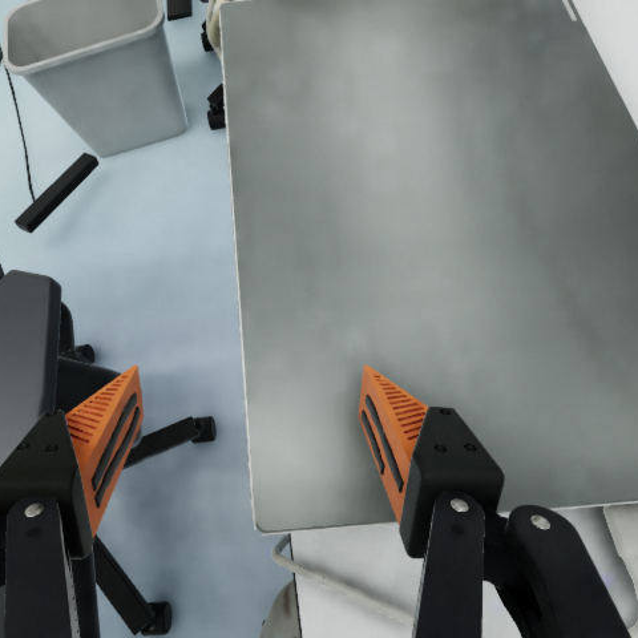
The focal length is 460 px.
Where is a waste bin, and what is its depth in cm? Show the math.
Location: (84, 49)
Edges: (32, 86), (171, 57)
Span in the image = √((171 − 32)² + (86 − 57)²) = 142 px
Actual span ≈ 34.1 cm
Depth = focal length × actual span ÷ span in the image = 460 × 34.1 ÷ 142 = 110.5 cm
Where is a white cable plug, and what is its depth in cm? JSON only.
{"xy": [633, 521], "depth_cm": 19.1}
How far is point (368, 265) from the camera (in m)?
0.23
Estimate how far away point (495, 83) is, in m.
0.27
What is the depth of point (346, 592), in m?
0.20
